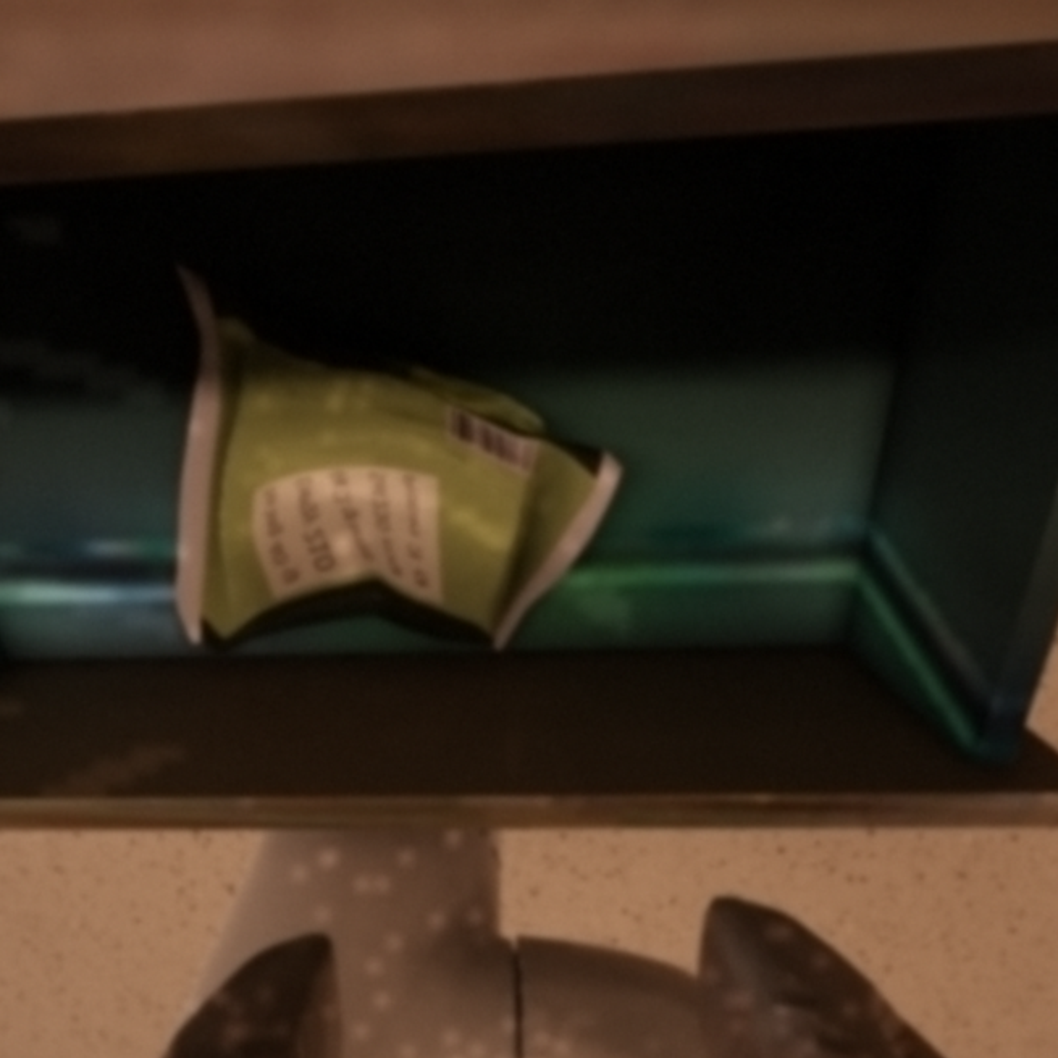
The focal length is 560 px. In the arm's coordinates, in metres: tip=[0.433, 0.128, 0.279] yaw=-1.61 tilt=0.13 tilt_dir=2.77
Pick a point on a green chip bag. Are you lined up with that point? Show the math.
Green chip bag: at (449, 493)
Going straight down, the gripper lands at: (515, 519)
Offset right in the picture ≈ -0.029 m
Offset up in the picture ≈ 0.012 m
Picture right, in the arm's axes = (cos(yaw), sin(yaw)) = (cos(-1.61), sin(-1.61)) = (-0.039, -0.999)
Picture up, in the arm's axes = (-sin(yaw), cos(yaw)) = (0.999, -0.039)
Move = offset right · picture right + offset up · picture up = -0.029 · (-0.039, -0.999) + 0.012 · (0.999, -0.039) = (0.013, 0.029) m
Goal = tip + move = (0.433, 0.128) + (0.013, 0.029) = (0.446, 0.157) m
Distance to move = √(0.013² + 0.029²) = 0.032 m
Lined up (within 0.02 m)? 0.032 ≥ 0.02, so no
